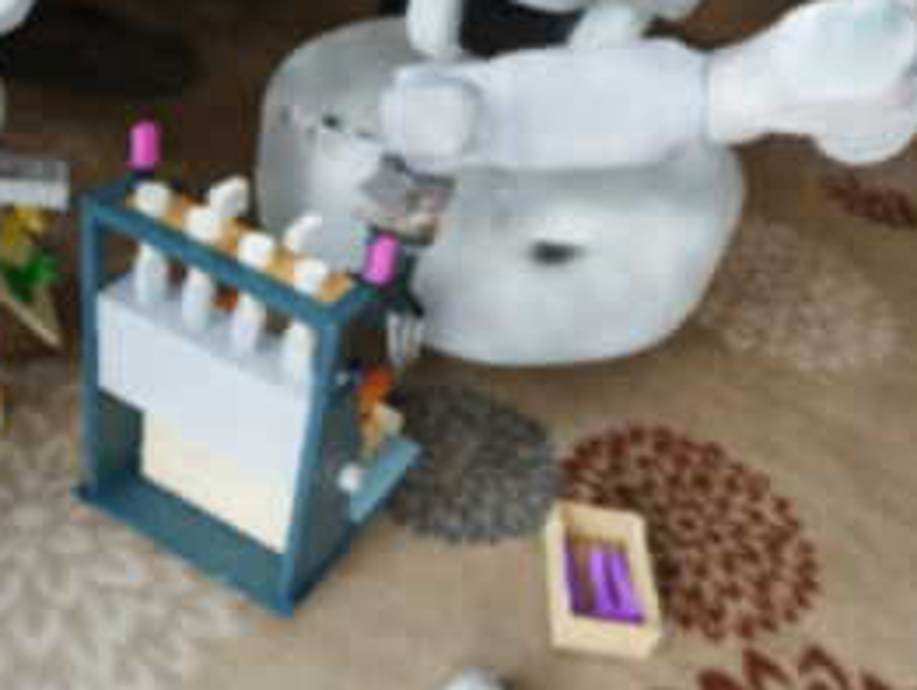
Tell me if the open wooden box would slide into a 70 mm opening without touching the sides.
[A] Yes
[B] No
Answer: B
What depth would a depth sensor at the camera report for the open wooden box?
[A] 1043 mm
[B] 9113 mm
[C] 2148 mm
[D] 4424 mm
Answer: A
